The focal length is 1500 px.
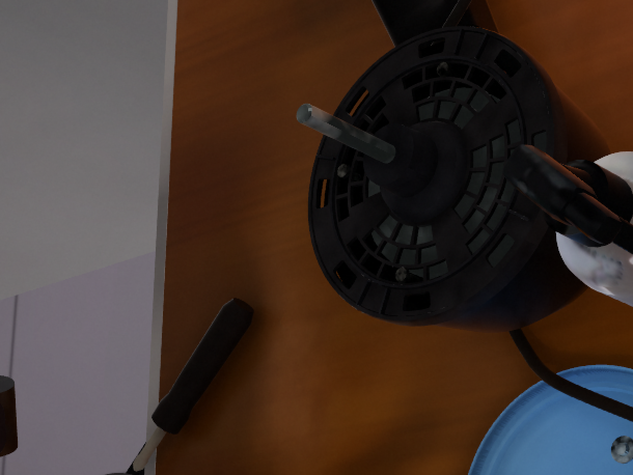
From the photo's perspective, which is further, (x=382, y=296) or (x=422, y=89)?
(x=422, y=89)

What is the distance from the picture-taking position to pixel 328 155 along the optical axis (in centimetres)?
66.4

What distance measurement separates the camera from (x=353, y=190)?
678 mm

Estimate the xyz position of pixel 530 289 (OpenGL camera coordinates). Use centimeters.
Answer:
(8.7, -2.1, -60.8)

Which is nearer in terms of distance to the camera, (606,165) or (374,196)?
(606,165)

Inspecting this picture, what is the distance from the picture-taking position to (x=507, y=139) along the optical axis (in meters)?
0.60

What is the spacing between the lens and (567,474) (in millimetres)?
640

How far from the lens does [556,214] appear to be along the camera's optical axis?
1.522 ft

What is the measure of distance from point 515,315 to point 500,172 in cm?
6.2

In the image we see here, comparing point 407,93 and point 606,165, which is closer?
point 606,165

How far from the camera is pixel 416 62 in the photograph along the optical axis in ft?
2.11

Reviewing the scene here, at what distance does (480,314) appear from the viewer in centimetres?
61.2

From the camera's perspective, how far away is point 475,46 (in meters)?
0.62

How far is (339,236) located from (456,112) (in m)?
0.07

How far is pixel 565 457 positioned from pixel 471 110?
15.5 cm

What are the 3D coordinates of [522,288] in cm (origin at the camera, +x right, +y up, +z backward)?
(8.3, -2.1, -60.4)

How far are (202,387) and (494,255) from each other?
237 mm
